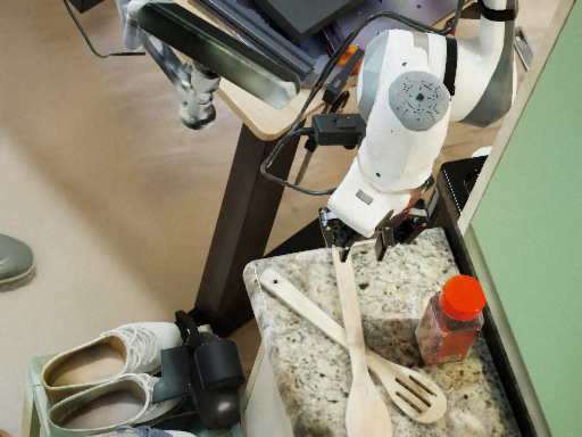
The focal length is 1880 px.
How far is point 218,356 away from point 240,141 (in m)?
0.334

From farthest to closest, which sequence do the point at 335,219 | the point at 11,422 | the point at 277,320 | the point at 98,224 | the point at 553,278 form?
the point at 98,224, the point at 11,422, the point at 277,320, the point at 335,219, the point at 553,278

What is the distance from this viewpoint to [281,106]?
79.33 inches

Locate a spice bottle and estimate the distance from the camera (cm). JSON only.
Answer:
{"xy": [435, 324], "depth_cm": 236.2}

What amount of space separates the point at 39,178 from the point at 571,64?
204.9cm

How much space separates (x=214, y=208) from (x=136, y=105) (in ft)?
0.870

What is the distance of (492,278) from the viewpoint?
179.7 centimetres

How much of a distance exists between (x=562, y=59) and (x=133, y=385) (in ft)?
4.341

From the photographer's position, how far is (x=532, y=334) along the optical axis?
172.6 centimetres

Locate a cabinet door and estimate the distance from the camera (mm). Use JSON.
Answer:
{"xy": [535, 66], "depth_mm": 1619}

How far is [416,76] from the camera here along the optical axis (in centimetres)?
208.5

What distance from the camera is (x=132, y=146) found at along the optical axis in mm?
3546

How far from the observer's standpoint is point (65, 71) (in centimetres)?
360.8

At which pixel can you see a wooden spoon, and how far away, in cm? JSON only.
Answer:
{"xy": [372, 414], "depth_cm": 237.3}

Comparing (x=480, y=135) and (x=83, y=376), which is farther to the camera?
(x=480, y=135)

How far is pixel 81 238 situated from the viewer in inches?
134.95

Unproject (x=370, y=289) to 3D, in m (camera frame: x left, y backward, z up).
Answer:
(-0.104, -2.478, -0.094)

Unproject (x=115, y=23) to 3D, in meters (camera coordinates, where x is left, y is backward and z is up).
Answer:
(0.344, -3.685, 0.382)

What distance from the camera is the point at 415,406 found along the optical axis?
239.9cm
